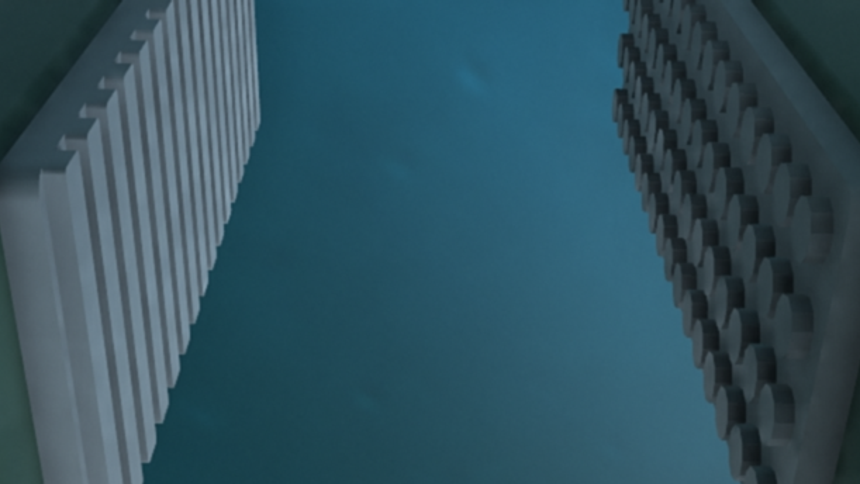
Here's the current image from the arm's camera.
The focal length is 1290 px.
| the surface at [708, 428]/the surface at [359, 31] closer to jaws | the surface at [359, 31] |
